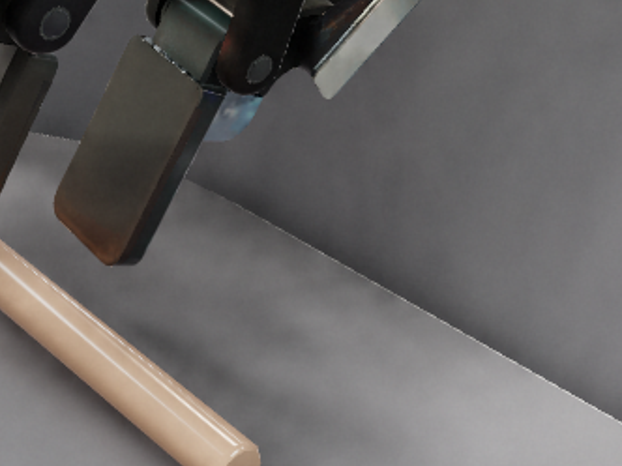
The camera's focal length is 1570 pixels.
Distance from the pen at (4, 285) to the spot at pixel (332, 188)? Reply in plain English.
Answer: Straight line: 157 mm.
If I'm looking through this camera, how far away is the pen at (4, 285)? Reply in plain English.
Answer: I'd say 266 mm.
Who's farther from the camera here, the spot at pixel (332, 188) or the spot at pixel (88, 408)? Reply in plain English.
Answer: That's the spot at pixel (332, 188).
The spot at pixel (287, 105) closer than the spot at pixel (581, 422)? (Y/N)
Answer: N
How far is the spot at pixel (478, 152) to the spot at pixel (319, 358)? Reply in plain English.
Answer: Just about 104 mm.
